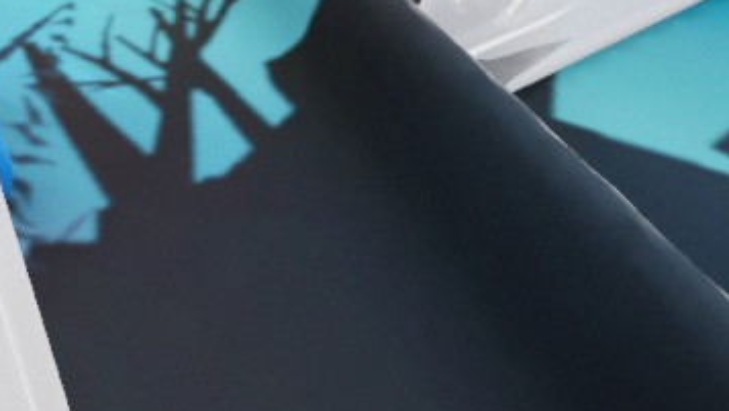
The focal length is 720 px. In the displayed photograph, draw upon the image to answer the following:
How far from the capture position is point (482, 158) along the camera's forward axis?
0.12m

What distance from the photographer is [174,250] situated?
0.404 feet

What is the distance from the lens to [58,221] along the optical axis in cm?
12.5

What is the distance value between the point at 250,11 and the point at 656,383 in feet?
0.39

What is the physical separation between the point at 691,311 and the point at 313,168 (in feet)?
0.22

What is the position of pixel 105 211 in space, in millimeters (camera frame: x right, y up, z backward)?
(-48, -1, -128)

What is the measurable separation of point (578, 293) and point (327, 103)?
65 mm

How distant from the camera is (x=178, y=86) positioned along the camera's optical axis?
0.509ft

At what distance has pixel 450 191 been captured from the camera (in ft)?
0.41

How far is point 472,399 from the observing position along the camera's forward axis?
109 millimetres

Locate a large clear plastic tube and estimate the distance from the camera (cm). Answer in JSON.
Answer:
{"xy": [499, 11], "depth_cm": 14.0}

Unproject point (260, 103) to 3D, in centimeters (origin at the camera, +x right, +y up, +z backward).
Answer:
(-2.3, 2.1, -15.3)

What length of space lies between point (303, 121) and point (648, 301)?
7.4 centimetres

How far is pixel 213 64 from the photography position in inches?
6.36

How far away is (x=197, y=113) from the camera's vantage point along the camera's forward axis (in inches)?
5.88
